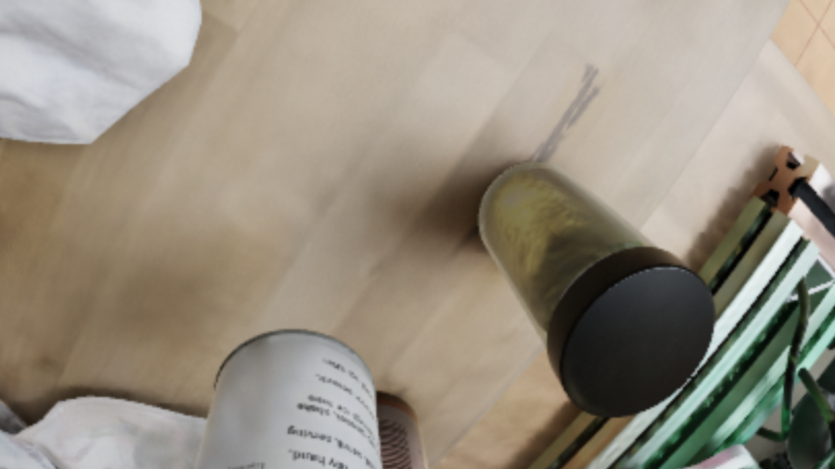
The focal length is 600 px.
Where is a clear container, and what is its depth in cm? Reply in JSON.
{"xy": [546, 235], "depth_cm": 18.4}
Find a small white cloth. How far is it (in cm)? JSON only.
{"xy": [138, 443], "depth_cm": 29.2}
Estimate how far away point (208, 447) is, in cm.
14.1
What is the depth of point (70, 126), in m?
0.208
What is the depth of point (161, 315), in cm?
26.4
